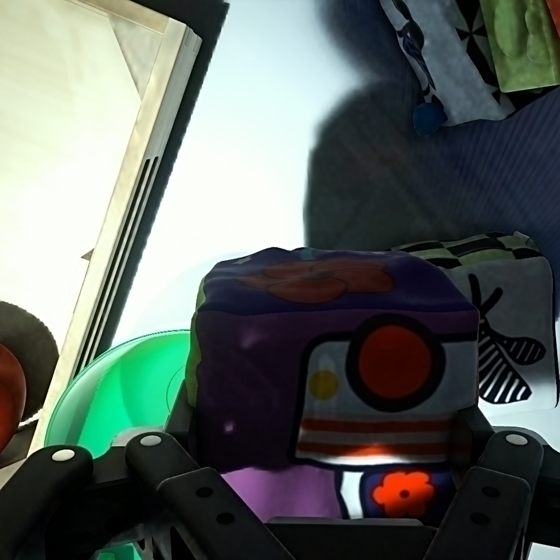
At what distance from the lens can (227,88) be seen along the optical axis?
0.33 meters

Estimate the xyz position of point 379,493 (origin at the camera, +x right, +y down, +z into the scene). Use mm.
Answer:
(27, 58, 161)

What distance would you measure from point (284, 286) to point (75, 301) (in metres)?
0.17

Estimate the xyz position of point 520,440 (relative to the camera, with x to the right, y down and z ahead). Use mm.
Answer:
(55, 37, 135)

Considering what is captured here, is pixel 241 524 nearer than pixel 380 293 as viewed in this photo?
Yes

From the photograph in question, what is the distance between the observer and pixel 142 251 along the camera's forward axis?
35.1 centimetres

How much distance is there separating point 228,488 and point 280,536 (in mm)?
13

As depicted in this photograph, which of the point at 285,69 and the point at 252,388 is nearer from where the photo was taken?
the point at 252,388

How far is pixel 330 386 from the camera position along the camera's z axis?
0.15 metres

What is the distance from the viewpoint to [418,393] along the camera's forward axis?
0.503 feet

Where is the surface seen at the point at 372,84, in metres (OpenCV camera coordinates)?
(0.051, -0.108, 0.326)

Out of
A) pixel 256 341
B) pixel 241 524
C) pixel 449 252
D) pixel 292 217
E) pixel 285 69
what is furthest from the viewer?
pixel 292 217

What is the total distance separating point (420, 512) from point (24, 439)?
27.8 cm

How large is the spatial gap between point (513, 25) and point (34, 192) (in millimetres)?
261

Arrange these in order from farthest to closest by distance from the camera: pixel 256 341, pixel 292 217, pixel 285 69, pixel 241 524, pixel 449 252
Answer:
pixel 292 217 → pixel 285 69 → pixel 449 252 → pixel 256 341 → pixel 241 524

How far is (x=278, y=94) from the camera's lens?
328 millimetres

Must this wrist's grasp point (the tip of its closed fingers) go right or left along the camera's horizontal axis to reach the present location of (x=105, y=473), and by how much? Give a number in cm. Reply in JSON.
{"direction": "left", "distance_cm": 5.1}

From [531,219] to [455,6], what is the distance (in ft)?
0.49

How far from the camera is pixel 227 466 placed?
0.519ft

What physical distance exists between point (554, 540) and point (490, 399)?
0.16 metres

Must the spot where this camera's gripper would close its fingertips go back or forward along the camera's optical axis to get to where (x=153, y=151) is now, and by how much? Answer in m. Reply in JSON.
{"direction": "forward", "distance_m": 0.114}

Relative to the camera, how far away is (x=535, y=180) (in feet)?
1.11

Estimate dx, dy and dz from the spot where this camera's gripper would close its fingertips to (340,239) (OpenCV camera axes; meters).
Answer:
(0.024, -0.061, 0.160)

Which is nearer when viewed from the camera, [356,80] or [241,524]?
[241,524]

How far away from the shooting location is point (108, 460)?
13.7cm

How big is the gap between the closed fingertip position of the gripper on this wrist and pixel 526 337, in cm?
13.8

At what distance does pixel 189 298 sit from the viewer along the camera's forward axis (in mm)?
359
